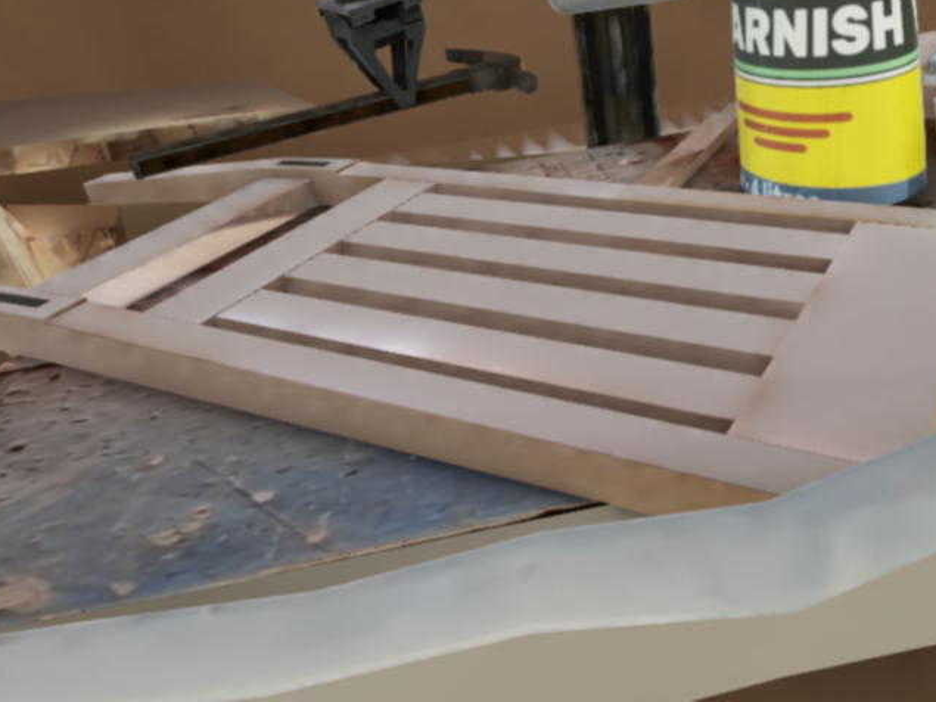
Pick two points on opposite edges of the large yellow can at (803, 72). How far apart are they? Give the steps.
Physical size ~ 15.2 cm
Opposite edges: (735, 76), (919, 66)
Size in the image = sqrt((919 - 735)**2 + (76 - 66)**2) = 184 px
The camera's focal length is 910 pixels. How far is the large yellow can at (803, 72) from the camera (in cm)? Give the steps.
Distance from the camera = focal length * physical size / size in the image = 910 * 15.2 / 184 = 75.2 cm
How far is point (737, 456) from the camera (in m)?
0.441
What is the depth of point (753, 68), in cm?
77.0
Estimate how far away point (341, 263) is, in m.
0.706
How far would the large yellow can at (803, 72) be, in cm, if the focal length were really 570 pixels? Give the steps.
Distance from the camera = focal length * physical size / size in the image = 570 * 15.2 / 184 = 47.1 cm
